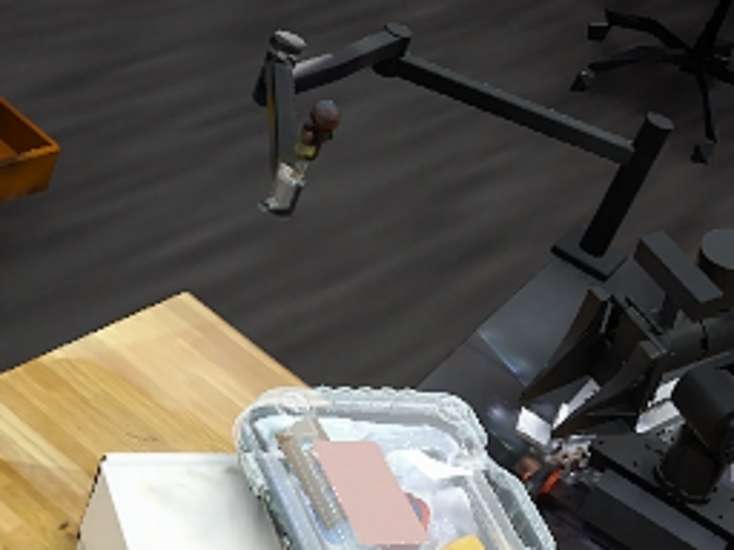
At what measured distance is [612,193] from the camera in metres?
2.16

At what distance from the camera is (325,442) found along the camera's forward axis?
1.44 meters

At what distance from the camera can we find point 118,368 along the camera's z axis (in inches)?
68.36

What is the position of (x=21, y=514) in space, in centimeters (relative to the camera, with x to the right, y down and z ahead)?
(-30.8, 21.3, 152.0)

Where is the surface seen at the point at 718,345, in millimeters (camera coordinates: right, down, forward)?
(319, 65, 1593)

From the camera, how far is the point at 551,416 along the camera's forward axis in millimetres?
1922

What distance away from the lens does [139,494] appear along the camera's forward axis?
1.43m

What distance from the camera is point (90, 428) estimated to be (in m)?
1.65

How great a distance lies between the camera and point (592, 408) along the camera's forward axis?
1544mm

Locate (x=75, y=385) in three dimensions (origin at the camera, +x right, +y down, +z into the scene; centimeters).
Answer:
(-28.7, 10.8, 169.1)

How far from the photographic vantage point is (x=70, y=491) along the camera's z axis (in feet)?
5.14

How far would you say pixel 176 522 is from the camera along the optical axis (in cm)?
141.9
